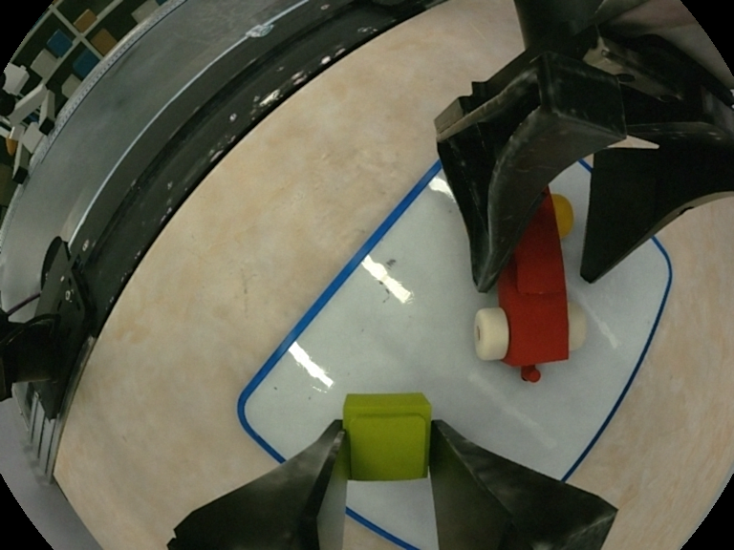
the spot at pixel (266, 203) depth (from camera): 184 mm
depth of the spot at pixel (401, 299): 161 mm
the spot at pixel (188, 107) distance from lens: 199 mm
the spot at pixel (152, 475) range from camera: 156 mm
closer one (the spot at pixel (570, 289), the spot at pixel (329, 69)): The spot at pixel (570, 289)
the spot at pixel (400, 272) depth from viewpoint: 164 mm
